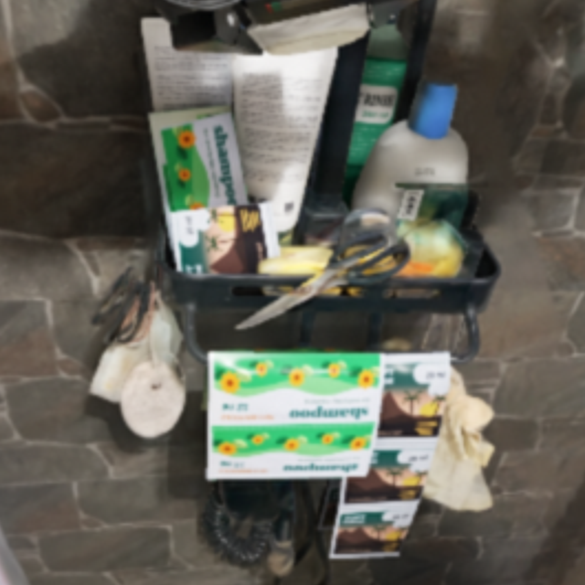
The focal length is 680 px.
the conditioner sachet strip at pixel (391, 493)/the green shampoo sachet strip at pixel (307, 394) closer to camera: green shampoo sachet strip
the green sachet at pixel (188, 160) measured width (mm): 58
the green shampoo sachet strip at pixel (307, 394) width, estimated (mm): 139
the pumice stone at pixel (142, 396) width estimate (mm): 58
